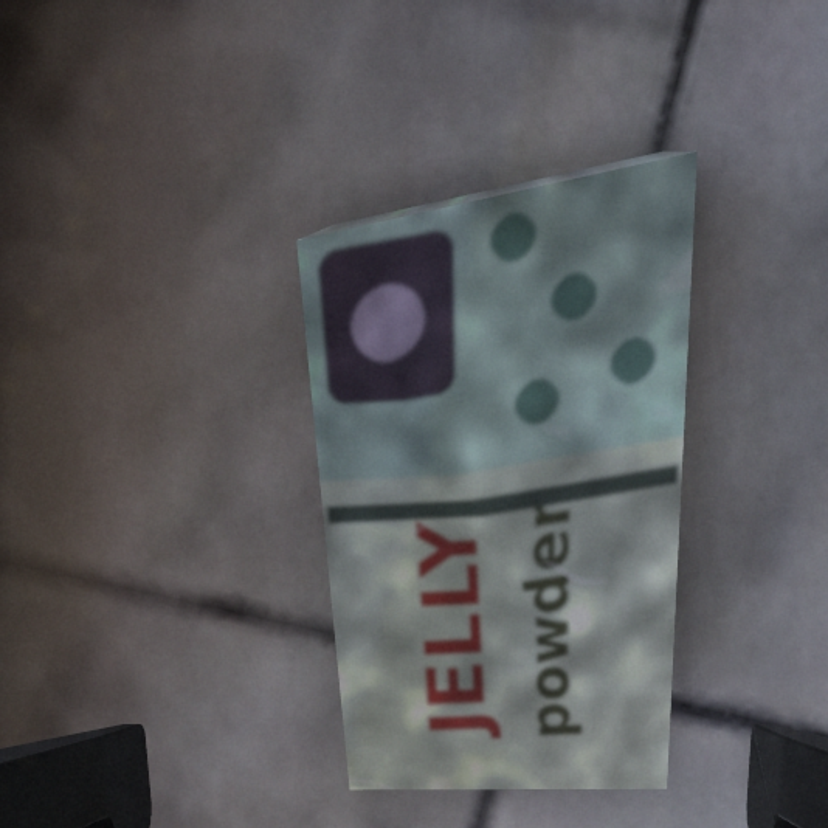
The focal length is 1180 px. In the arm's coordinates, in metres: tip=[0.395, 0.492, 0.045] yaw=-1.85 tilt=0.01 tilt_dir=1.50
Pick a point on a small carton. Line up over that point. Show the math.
Small carton: pixel (568, 329)
Going straight down, the gripper lands at: (464, 619)
Offset right in the picture ~ 0.018 m
Offset up in the picture ~ 0.052 m
Picture right, in the arm's axes = (cos(yaw), sin(yaw)) = (cos(-1.85), sin(-1.85)) = (-0.276, -0.961)
Picture up, in the arm's axes = (-sin(yaw), cos(yaw)) = (0.961, -0.276)
Move = offset right * picture right + offset up * picture up = 0.018 * (-0.276, -0.961) + 0.052 * (0.961, -0.276) = (0.045, -0.032) m
Goal = tip + move = (0.395, 0.492) + (0.045, -0.032) = (0.440, 0.460) m
Length of the move = sqrt(0.045**2 + (-0.032)**2) = 0.055 m
Lined up before moving (within 0.02 m)? 0.055 >= 0.02, so no
